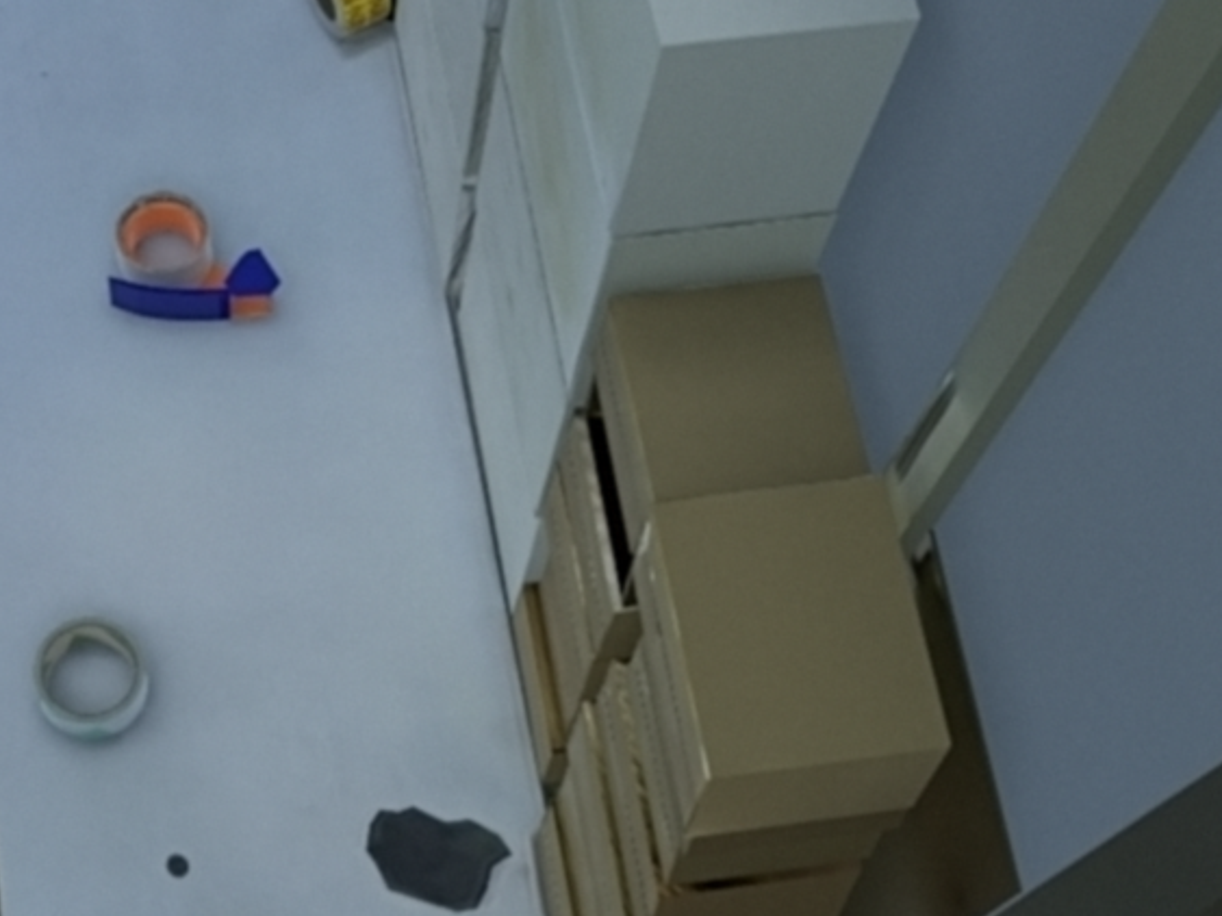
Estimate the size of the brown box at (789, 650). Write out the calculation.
Actual size ~ 18.9 cm
Edge pixels: (758, 491), (822, 819)
Size in the image = sqrt((822 - 758)**2 + (819 - 491)**2) = 334 px
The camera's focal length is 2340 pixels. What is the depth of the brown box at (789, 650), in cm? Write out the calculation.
Distance = focal length * actual size / size in the image = 2340 * 18.9 / 334 = 132.4 cm
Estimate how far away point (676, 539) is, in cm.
130.5
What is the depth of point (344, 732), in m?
1.952
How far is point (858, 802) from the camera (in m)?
1.322
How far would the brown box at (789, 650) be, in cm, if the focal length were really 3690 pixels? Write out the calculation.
Distance = focal length * actual size / size in the image = 3690 * 18.9 / 334 = 208.8 cm
